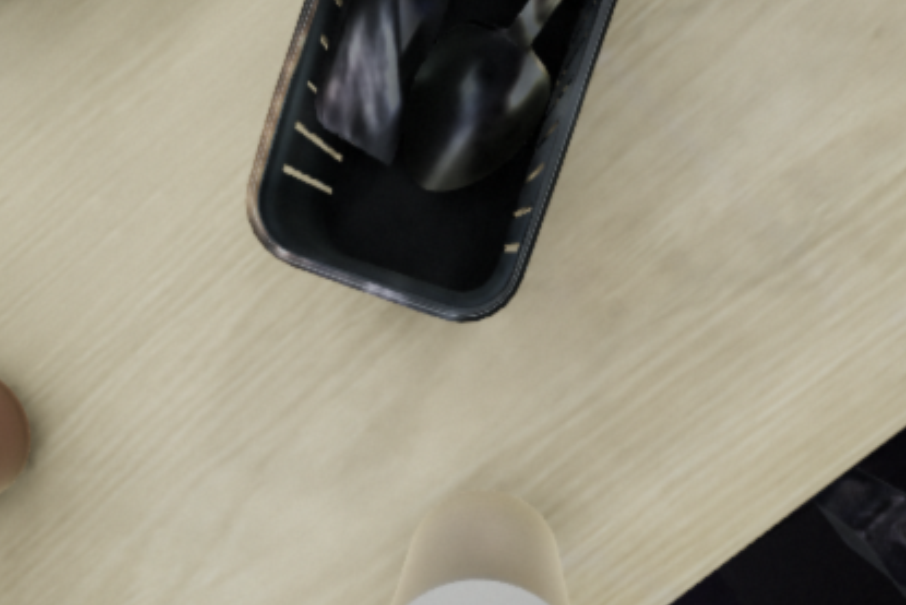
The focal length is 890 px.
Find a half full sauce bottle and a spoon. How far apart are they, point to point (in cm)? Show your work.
Half full sauce bottle: at (472, 568), depth: about 20.7 cm
Spoon: at (507, 92), depth: about 24.5 cm
Offset across the image: about 12.5 cm
Depth offset = 24.5 - 20.7 = 3.8 cm
Straight-line distance = sqrt(offset across the image^2 + depth offset^2) = sqrt(12.5^2 + 3.8^2) = 13.1 cm
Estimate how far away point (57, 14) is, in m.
0.291
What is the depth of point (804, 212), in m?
0.299
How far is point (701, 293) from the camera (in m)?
0.304
